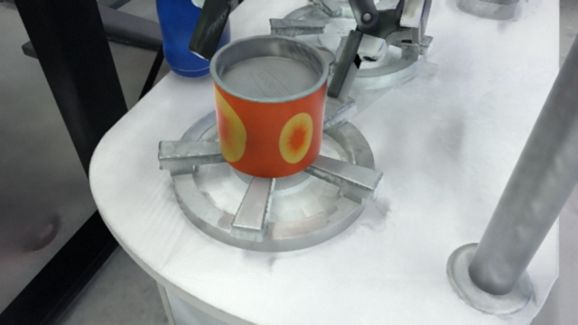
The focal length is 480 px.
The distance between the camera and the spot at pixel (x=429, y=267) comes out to 27.0 cm.
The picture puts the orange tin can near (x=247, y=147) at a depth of 26.8 cm.
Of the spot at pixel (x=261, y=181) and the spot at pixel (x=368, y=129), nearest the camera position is the spot at pixel (x=261, y=181).
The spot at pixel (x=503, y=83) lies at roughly 40.0 cm from the camera.
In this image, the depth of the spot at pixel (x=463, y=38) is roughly 45.1 cm.
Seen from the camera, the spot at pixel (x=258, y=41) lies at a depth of 28.7 cm.
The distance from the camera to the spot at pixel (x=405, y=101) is 38.0 cm.
